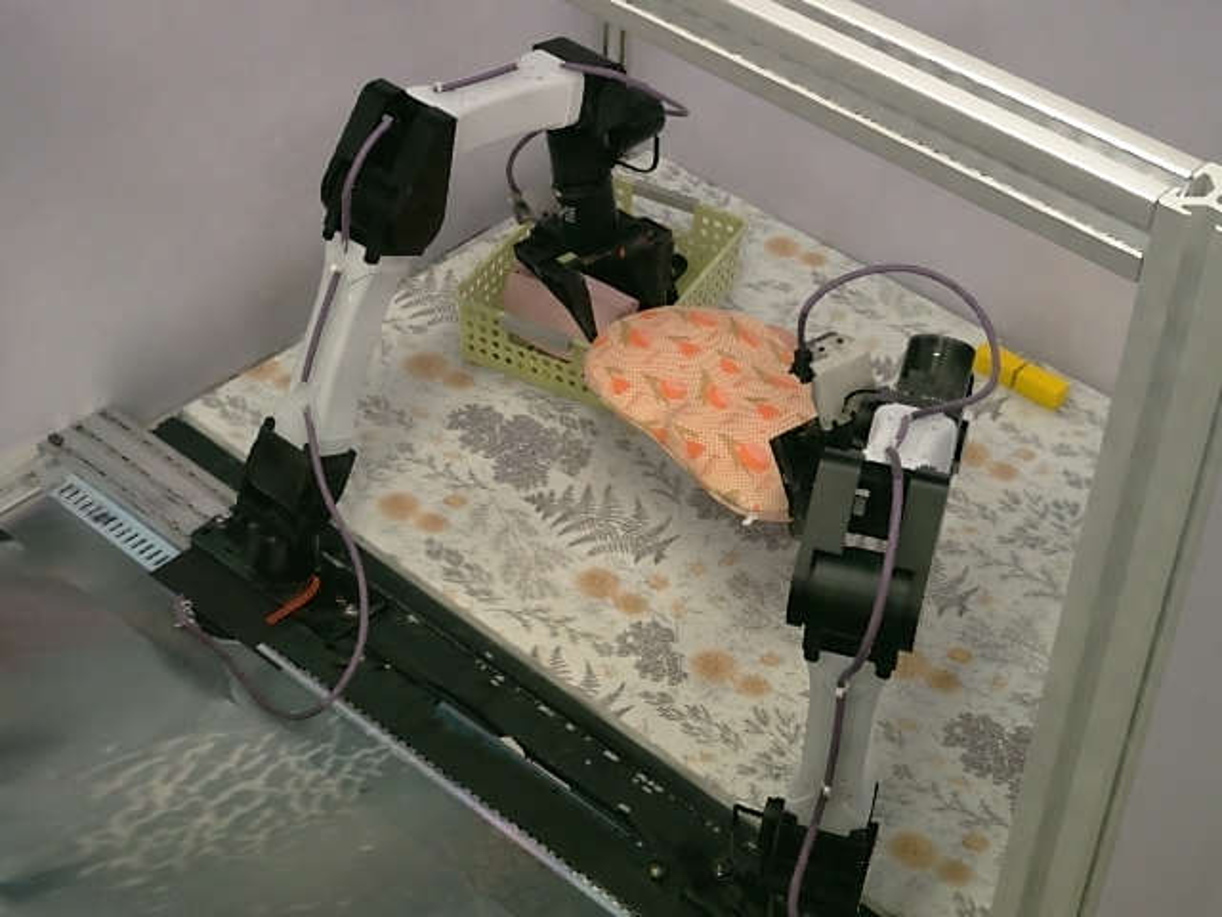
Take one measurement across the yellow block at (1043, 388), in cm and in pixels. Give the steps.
Real span ~ 5.8 cm
Edge pixels: (1016, 374), (1066, 400)
Span in the image = sqrt((1066 - 1016)**2 + (400 - 374)**2) = 56 px
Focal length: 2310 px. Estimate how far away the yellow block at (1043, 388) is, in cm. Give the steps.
Depth = focal length * real span / span in the image = 2310 * 5.8 / 56 = 239.2 cm
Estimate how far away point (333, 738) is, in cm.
198.9
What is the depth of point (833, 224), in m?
2.58
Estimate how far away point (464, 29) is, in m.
2.48
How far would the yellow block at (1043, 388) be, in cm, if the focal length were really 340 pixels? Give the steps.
Depth = focal length * real span / span in the image = 340 * 5.8 / 56 = 35.2 cm
